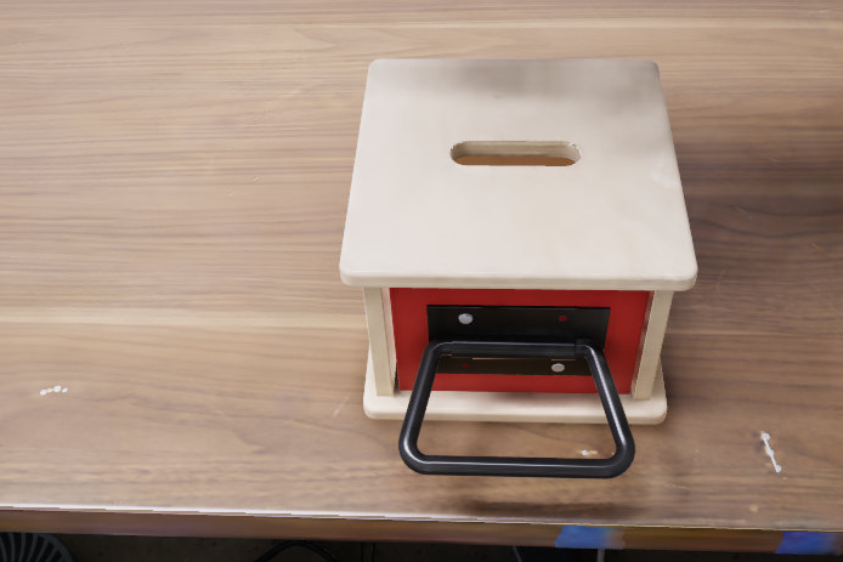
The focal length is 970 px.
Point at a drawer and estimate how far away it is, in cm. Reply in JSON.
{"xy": [542, 327], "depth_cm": 44.0}
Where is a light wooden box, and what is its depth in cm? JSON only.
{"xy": [634, 204], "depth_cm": 42.8}
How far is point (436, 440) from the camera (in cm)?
47.5
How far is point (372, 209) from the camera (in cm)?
43.1
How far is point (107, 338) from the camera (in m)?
0.525
